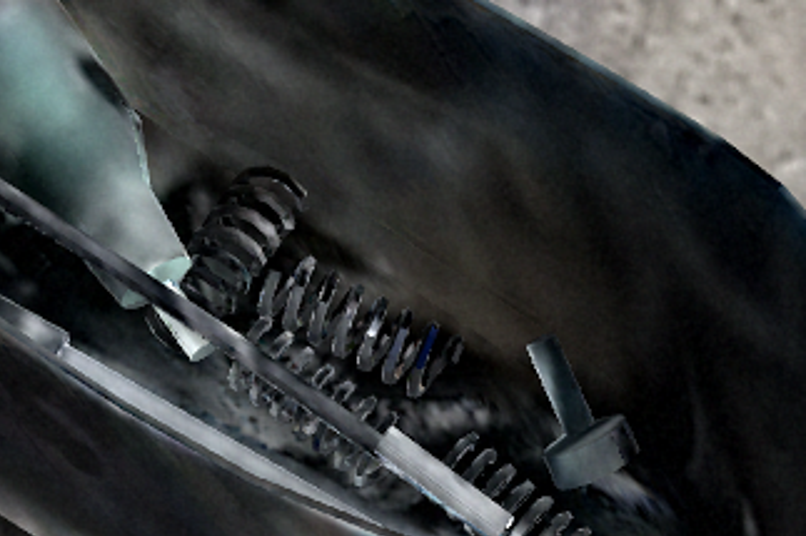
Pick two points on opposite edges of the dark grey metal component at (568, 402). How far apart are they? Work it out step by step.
Actual span: about 3.3 cm
Opposite edges: (539, 336), (602, 478)
Span in the image = sqrt((602 - 539)^2 + (478 - 336)^2) = 155 px
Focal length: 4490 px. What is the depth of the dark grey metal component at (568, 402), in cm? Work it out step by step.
Depth = focal length * actual span / span in the image = 4490 * 3.3 / 155 = 95.6 cm
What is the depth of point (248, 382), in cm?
97.4
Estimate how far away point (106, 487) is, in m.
0.898
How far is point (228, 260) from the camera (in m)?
0.973
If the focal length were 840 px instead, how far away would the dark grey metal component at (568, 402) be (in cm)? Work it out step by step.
Depth = focal length * actual span / span in the image = 840 * 3.3 / 155 = 17.9 cm
